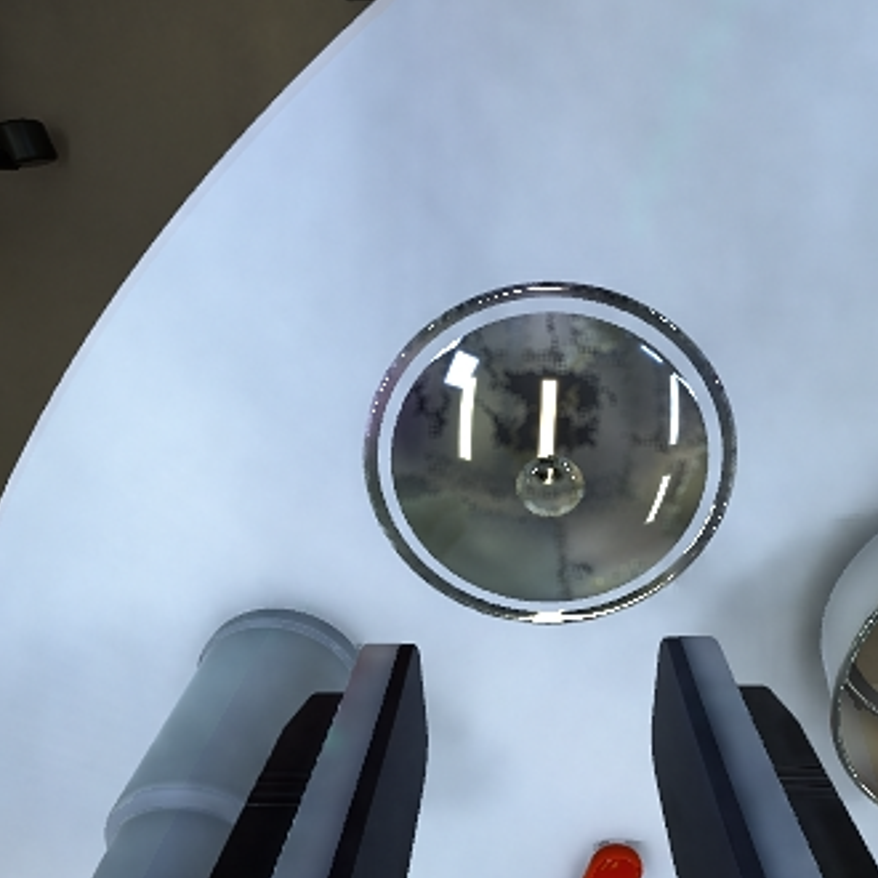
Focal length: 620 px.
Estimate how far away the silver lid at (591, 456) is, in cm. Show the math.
Actual size ≈ 7.7 cm
Edges: (391, 456), (707, 456)
Size in the image = 707 - 391 = 316 px
Distance = focal length · actual size / size in the image = 620 · 7.7 / 316 = 15.1 cm
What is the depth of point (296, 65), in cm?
74.0
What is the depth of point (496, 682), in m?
0.178
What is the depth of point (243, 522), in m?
0.159
